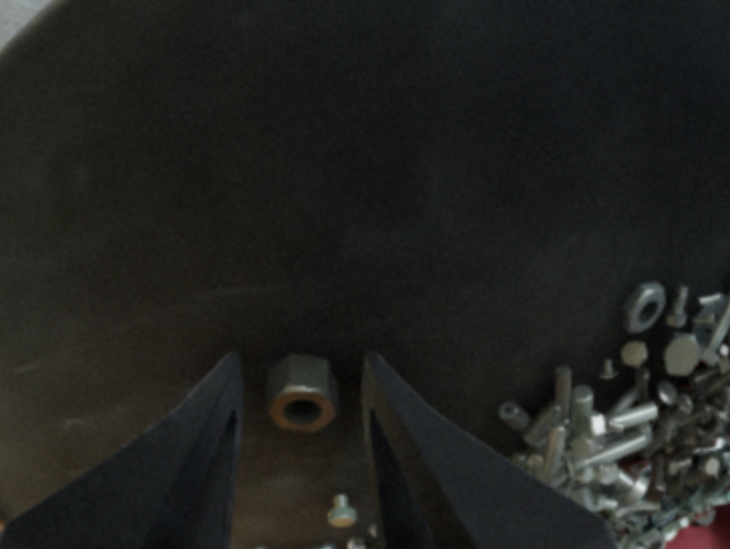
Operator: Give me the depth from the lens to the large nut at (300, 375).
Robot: Estimated at 10.1 cm.
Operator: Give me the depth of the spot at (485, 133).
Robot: Estimated at 8.5 cm.
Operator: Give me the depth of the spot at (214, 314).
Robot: Estimated at 10.0 cm.
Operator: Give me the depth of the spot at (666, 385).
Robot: Estimated at 13.9 cm.
